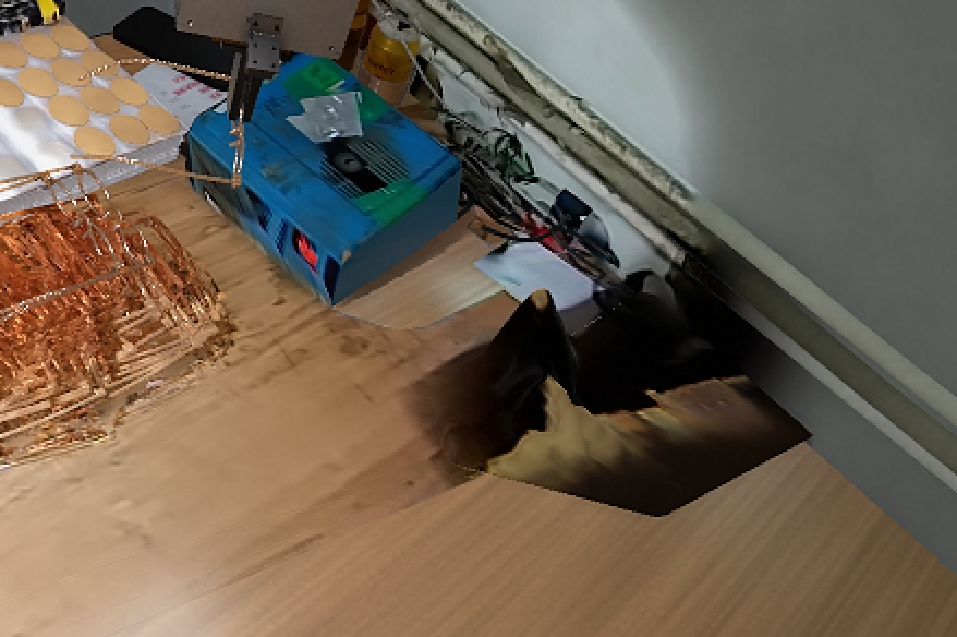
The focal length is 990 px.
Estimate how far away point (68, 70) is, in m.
1.10
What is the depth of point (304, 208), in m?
1.01
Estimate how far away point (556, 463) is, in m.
1.01
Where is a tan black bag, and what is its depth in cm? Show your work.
Location: (624, 409)
Edges: (499, 330), (692, 500)
Size in pixels = √((692 − 499)² + (500 − 330)²) = 257 px
Real size ≈ 26.9 cm
Distance = focal length × real size ÷ size in pixels = 990 × 26.9 ÷ 257 = 103.6 cm
